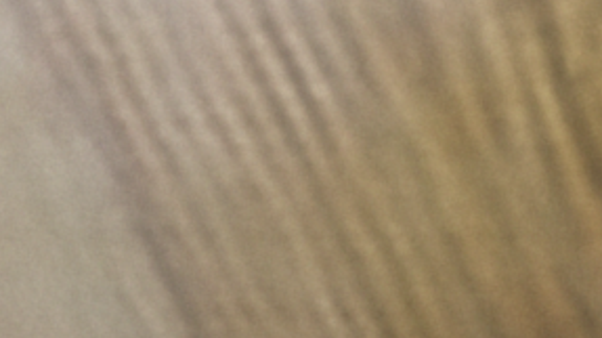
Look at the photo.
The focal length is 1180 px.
- The point at <349, 313> and the point at <445, 45>: distance in inches? Reply in plain English.
- I get 1.6 inches.
- The point at <401, 45> and the point at <309, 252>: distance in inches? Reply in plain English.
- I get 1.2 inches.
- The point at <108, 59> and the point at <414, 282>: distance in inches? Reply in plain English.
- I get 2.0 inches.
- What is the distance between the camera and the point at <309, 252> in inches? Reply in plain English.
- Around 6.4 inches.
- What is the distance between the camera and the point at <445, 45> in inches? Reply in plain English.
- The camera is 6.1 inches from the point at <445, 45>.
- The point at <170, 238> is less than 20 inches from camera, true? Yes or no?
- Yes
- Estimate how far from the lens the point at <401, 45> is. Report lengths in inches. Reply in plain English.
- The depth is 6.1 inches.
